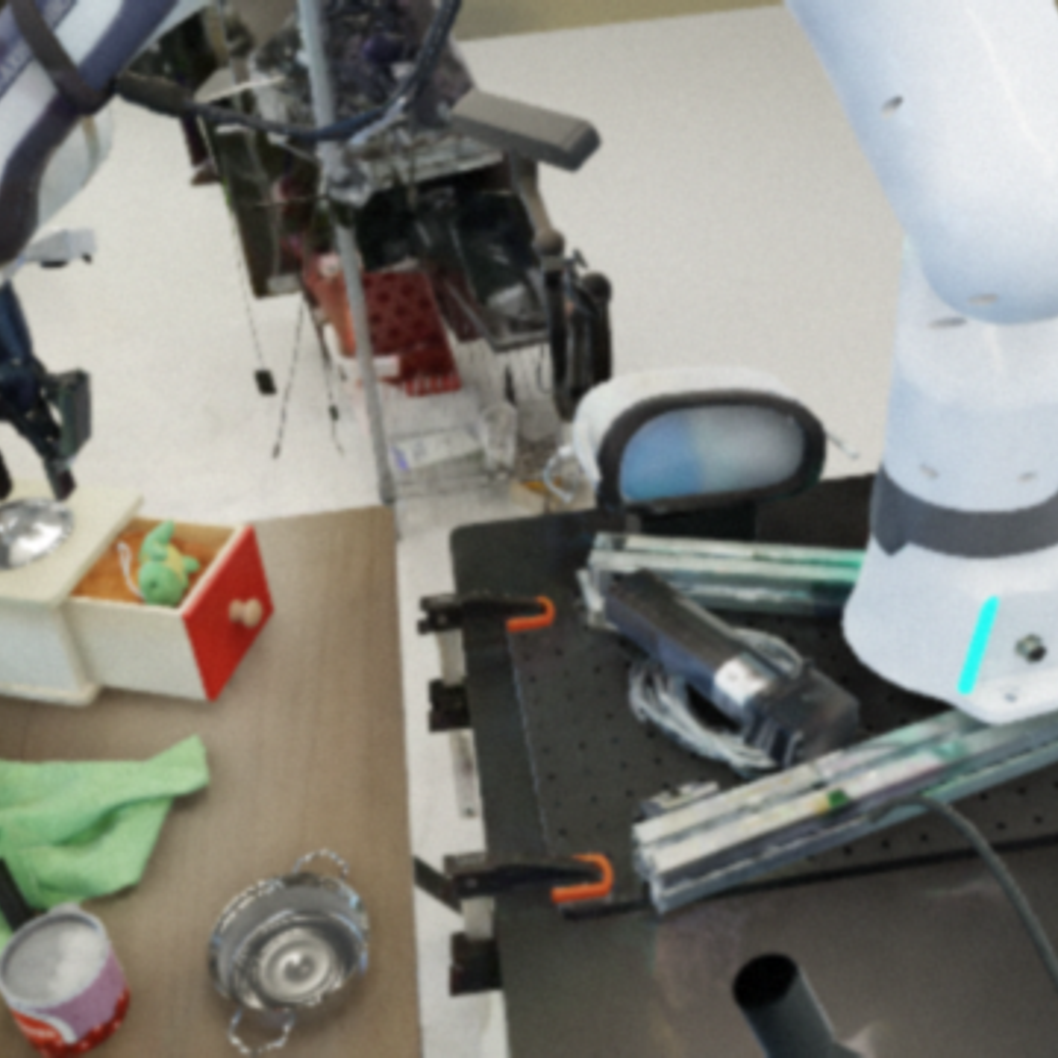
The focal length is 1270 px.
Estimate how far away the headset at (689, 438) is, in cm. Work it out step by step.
Real size: about 21.1 cm
Edges: (558, 451), (828, 426)
Size in the image = sqrt((828 - 558)^2 + (451 - 426)^2) = 271 px
Distance = focal length * real size / size in the image = 1270 * 21.1 / 271 = 98.9 cm
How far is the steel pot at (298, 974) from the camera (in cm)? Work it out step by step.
Real size: about 9.8 cm
Edges: (221, 993), (364, 907)
Size in the image = sqrt((364 - 221)^2 + (993 - 907)^2) = 167 px
Distance = focal length * real size / size in the image = 1270 * 9.8 / 167 = 74.5 cm
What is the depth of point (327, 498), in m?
2.51
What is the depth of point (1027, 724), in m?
0.83
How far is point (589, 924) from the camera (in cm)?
79.5
